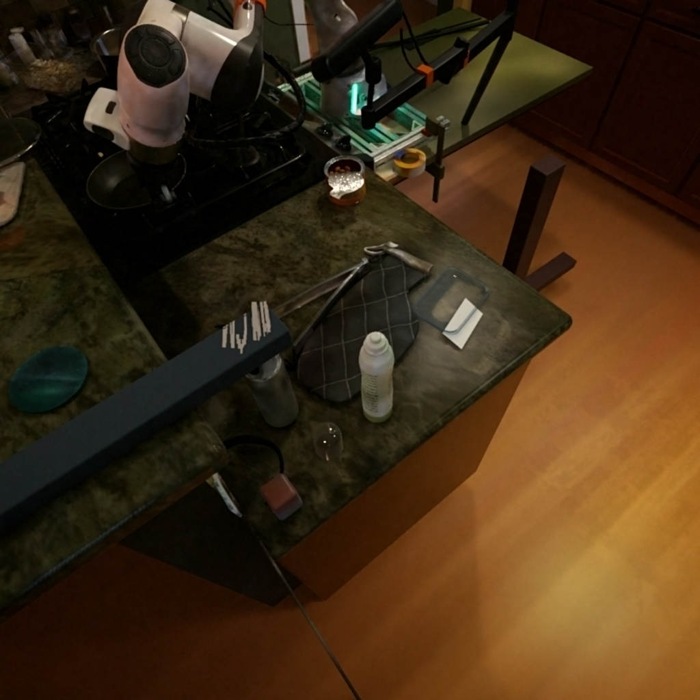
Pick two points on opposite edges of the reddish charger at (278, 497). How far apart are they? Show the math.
Physical size ≈ 3.9 cm
Edges: (269, 505), (293, 488)
Apparent size = √((293 − 269)² + (505 − 488)²) = 29 px
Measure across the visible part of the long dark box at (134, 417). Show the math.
Physical size ≈ 6.6 cm
Edges: (118, 391), (148, 438)
Apparent size = √((148 − 118)² + (438 − 391)²) = 56 px
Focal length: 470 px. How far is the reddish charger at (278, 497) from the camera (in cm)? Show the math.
Distance from the camera = focal length × physical size / apparent size = 470 × 3.9 / 29 = 63.2 cm
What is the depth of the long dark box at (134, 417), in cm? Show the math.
Distance from the camera = focal length × physical size / apparent size = 470 × 6.6 / 56 = 55.4 cm
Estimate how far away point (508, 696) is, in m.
1.28
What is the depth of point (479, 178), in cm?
243.0
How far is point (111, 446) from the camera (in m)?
0.53
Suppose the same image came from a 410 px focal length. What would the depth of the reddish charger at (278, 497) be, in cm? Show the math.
Distance from the camera = focal length × physical size / apparent size = 410 × 3.9 / 29 = 55.1 cm
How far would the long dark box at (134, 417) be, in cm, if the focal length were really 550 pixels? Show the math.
Distance from the camera = focal length × physical size / apparent size = 550 × 6.6 / 56 = 64.8 cm
